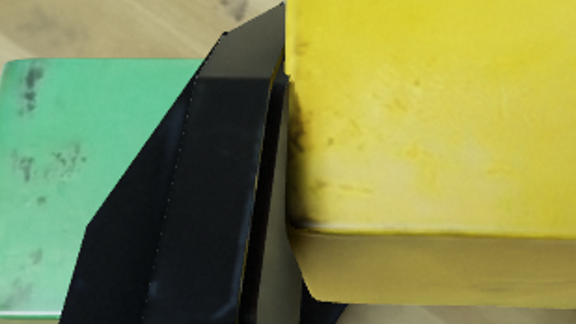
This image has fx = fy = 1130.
the point at (329, 257) observed depth:
10.3 centimeters
the point at (513, 10) distance from the point at (409, 82):
1.1 centimeters
d(the point at (329, 257), the point at (159, 155)):
1.9 centimeters
the point at (288, 75) to the point at (565, 157) dist:
2.4 centimeters
the point at (409, 82) camera range:
9.5 centimeters
